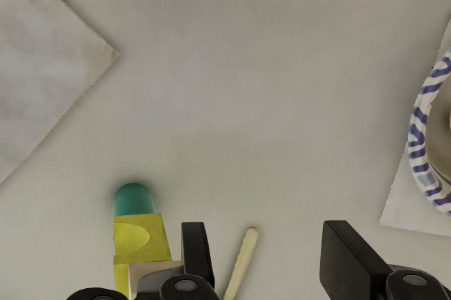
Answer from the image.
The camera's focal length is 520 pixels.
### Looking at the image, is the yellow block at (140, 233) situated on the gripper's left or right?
left

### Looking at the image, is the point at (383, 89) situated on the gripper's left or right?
right

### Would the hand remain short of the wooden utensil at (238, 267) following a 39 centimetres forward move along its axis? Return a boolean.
false

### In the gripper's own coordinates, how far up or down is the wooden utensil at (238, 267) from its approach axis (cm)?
down by 11.2 centimetres

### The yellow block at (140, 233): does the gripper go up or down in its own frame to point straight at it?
down

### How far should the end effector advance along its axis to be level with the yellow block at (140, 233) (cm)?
12.9 centimetres

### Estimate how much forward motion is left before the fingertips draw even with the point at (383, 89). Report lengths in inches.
8.6 inches

